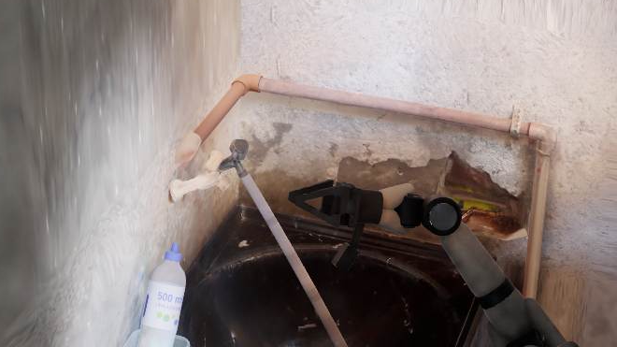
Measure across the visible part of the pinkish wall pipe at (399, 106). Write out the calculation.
Physical size ~ 45.9 cm
Endpoints: (259, 83), (511, 126)
Size in the image = sqrt((511 - 259)**2 + (126 - 83)**2) = 256 px
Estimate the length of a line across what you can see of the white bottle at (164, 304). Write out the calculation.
Physical size ~ 5.9 cm
Endpoints: (144, 301), (181, 308)
Size in the image = sqrt((181 - 144)**2 + (308 - 301)**2) = 38 px
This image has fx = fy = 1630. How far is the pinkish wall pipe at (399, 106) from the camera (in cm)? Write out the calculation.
Depth = focal length * physical size / size in the image = 1630 * 45.9 / 256 = 292.3 cm
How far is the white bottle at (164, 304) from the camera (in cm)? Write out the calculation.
Depth = focal length * physical size / size in the image = 1630 * 5.9 / 38 = 253.1 cm
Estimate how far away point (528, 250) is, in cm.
291.8
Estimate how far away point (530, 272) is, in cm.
293.4
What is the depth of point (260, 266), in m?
2.995
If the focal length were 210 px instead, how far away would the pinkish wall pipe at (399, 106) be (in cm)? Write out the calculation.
Depth = focal length * physical size / size in the image = 210 * 45.9 / 256 = 37.7 cm
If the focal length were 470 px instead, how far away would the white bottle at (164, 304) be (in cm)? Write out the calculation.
Depth = focal length * physical size / size in the image = 470 * 5.9 / 38 = 73.0 cm
